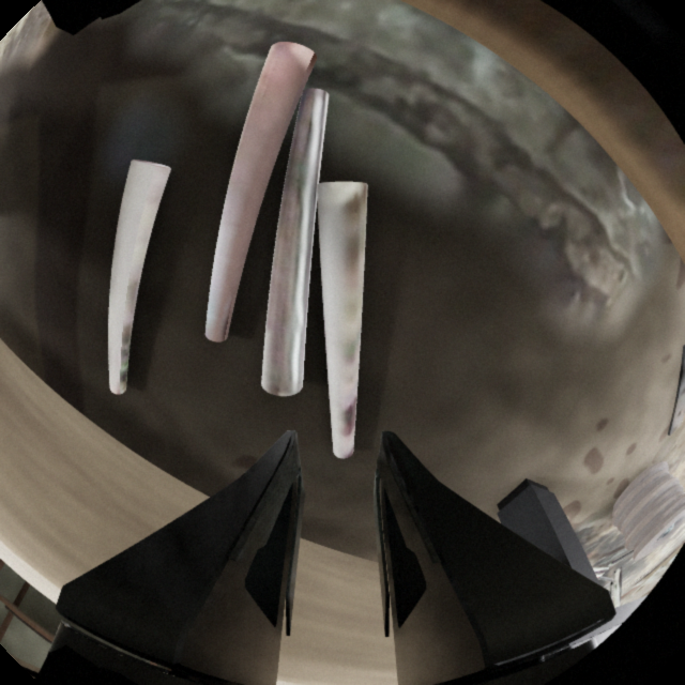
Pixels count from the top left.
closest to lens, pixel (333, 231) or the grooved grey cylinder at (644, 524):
pixel (333, 231)
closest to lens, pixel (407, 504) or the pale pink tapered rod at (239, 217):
pixel (407, 504)
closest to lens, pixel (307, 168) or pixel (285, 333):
pixel (307, 168)
